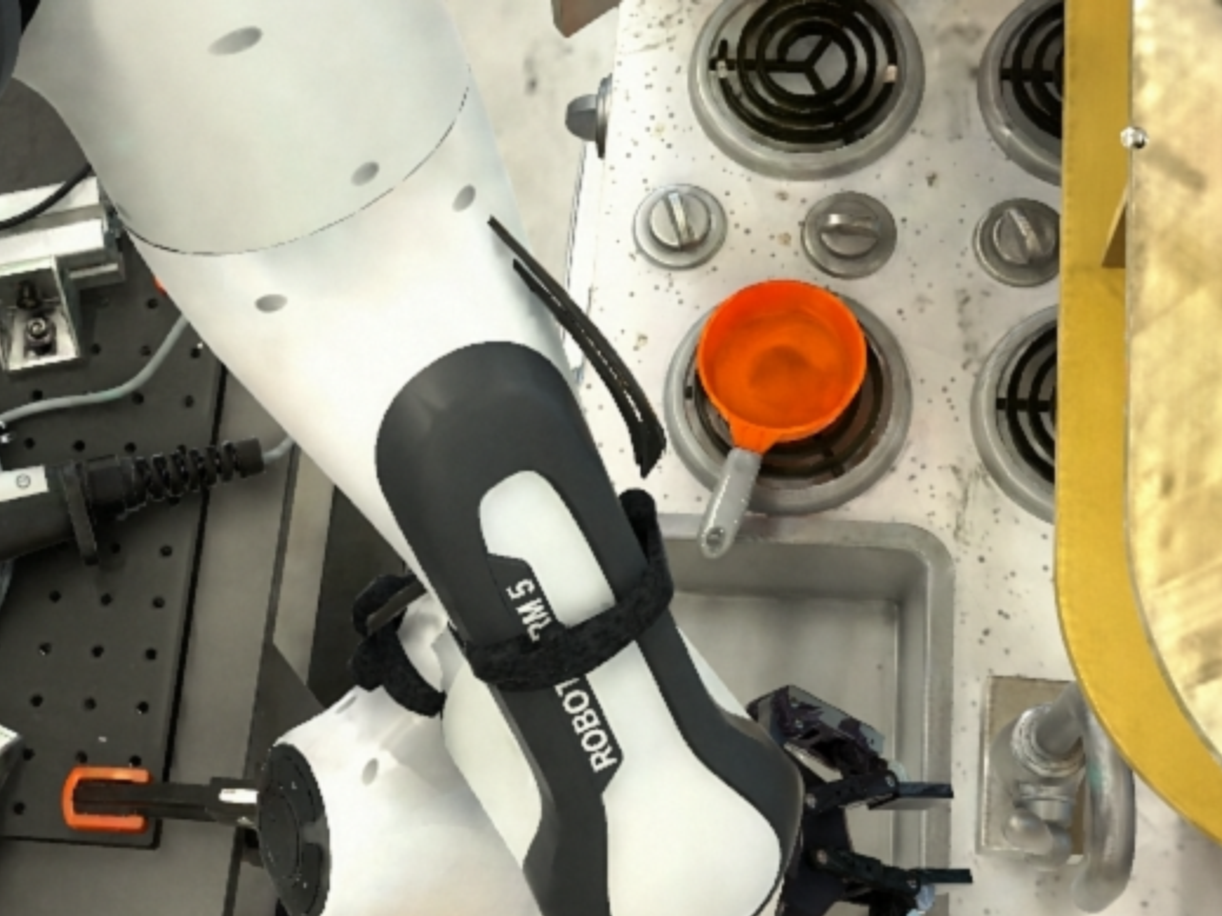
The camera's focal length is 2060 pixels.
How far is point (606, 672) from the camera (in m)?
0.626
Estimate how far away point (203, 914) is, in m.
0.927
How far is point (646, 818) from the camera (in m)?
0.658
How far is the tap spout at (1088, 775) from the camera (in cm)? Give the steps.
Physical span ≈ 9.4 cm
Edges: (1068, 685), (1117, 899)
Span in pixels = √((1117 - 1068)² + (899 - 685)²) = 220 px
Depth = focal length × physical span / span in pixels = 2060 × 9.4 / 220 = 88.0 cm
